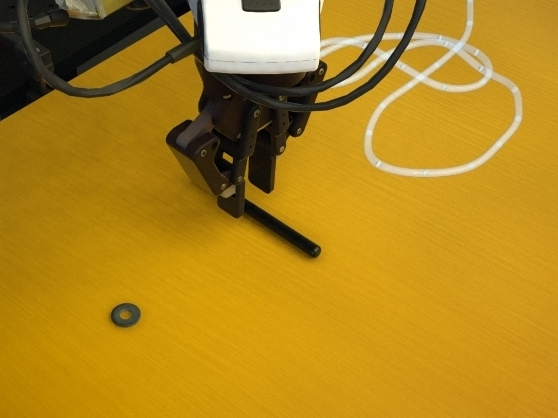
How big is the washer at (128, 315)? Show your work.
Actual size ~ 2.1 cm
Opposite edges: (110, 315), (141, 315)
Size in pixels = 141 - 110 = 31 px
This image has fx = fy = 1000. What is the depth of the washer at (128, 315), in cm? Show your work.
Depth = focal length * actual size / size in pixels = 1000 * 2.1 / 31 = 67.7 cm
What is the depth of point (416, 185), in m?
0.788
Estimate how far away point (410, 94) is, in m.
0.868
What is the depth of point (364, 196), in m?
0.777
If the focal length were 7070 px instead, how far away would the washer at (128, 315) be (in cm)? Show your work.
Depth = focal length * actual size / size in pixels = 7070 * 2.1 / 31 = 478.9 cm
